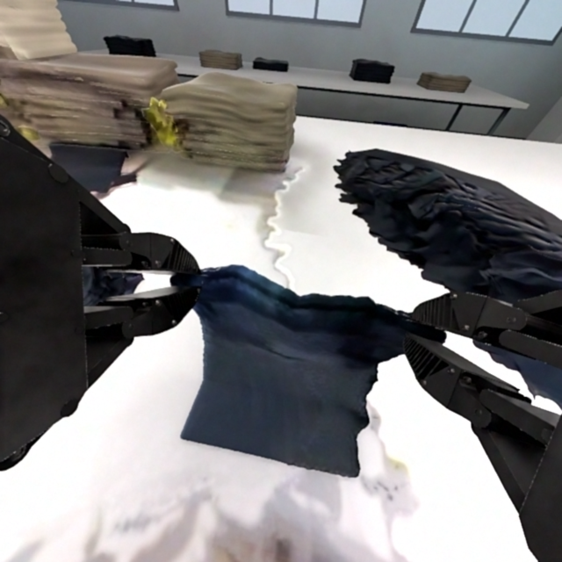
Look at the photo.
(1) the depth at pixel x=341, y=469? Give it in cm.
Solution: 25.5 centimetres from the camera.
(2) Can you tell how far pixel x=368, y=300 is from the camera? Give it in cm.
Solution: The depth is 16.9 centimetres.
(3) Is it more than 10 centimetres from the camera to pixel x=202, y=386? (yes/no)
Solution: Yes.
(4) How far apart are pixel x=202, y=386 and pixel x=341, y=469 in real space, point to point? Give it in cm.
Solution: Straight line: 21.0 centimetres.
